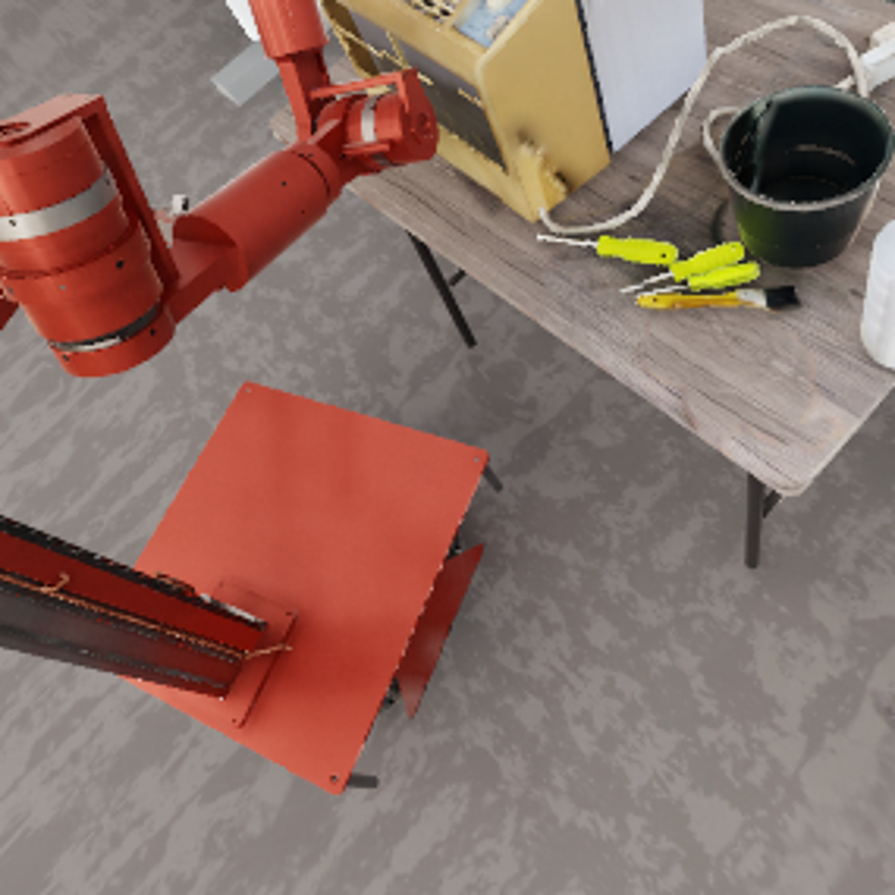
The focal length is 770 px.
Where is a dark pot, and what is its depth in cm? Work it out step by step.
Location: (836, 146)
Endpoints: (807, 85), (807, 266)
Apparent span = 266 − 85 = 181 px
True span ≈ 19.0 cm
Distance = focal length × true span / apparent span = 770 × 19.0 / 181 = 80.8 cm
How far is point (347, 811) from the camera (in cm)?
136.8
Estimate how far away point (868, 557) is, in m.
1.336
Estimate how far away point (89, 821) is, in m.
1.482
